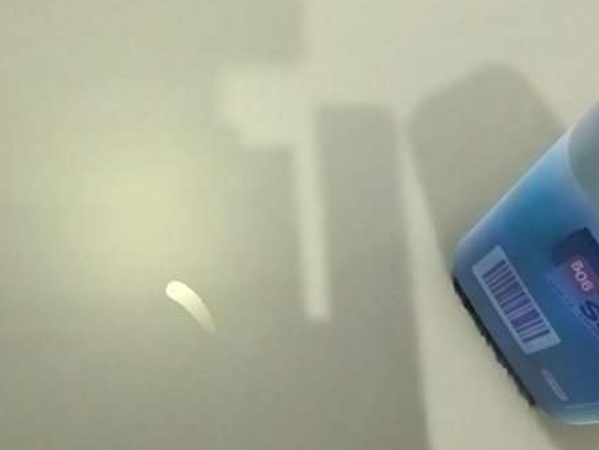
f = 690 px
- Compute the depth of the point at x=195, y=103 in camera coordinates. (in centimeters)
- 21.2 centimeters
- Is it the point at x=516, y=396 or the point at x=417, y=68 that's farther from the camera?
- the point at x=417, y=68
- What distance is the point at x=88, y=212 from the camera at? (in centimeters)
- 19.9 centimeters
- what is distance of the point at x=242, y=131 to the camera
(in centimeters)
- 21.0 centimeters
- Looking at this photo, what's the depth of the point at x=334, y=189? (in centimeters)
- 20.6 centimeters
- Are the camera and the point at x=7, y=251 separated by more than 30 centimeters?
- no
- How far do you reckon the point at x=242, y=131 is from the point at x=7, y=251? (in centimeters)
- 7.7 centimeters
